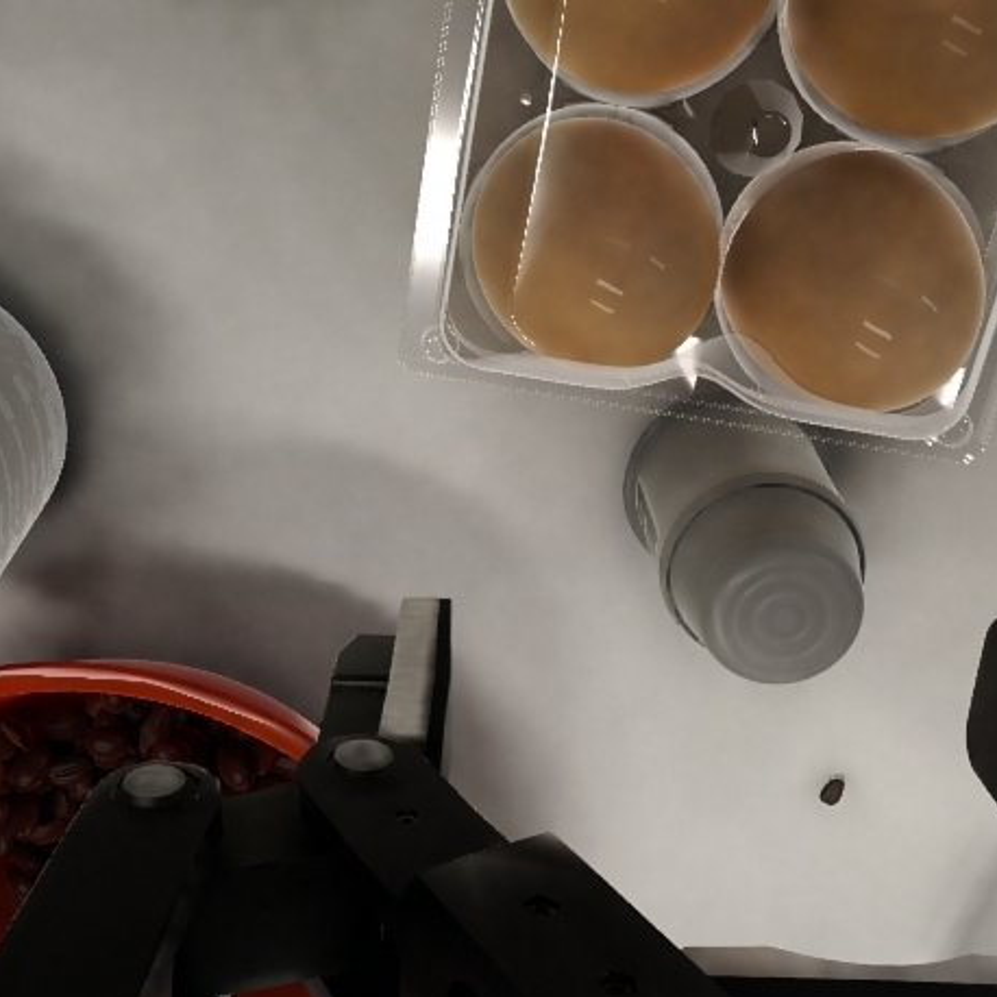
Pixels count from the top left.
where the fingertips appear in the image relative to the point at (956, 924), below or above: Above.
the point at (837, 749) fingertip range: 0.16 metres.
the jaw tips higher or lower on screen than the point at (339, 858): Higher.
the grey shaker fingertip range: 0.05 metres.
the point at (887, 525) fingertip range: 0.14 metres.
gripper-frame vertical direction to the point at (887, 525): Down.
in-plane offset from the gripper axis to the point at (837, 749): Right: 0.06 metres / down: 0.09 metres.
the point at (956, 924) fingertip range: 0.20 metres.
